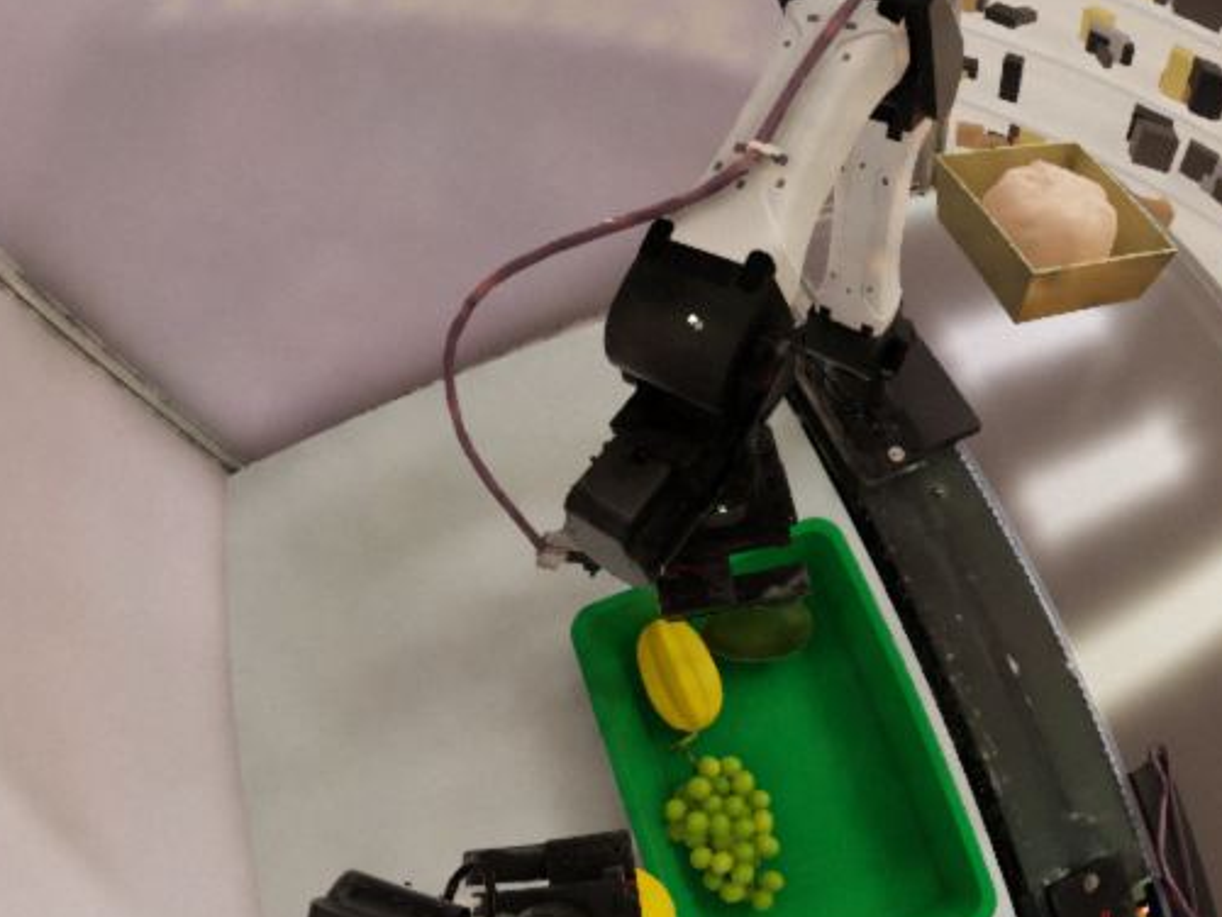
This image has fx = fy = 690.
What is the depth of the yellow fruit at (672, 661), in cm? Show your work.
Real span ≈ 10.2 cm
Edge pixels: (653, 622), (705, 726)
Apparent span = sqrt((705 - 653)^2 + (726 - 622)^2) = 116 px
Depth = focal length * real span / apparent span = 690 * 10.2 / 116 = 60.7 cm
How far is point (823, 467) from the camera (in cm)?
66.9
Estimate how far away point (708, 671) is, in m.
0.572
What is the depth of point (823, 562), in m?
0.593
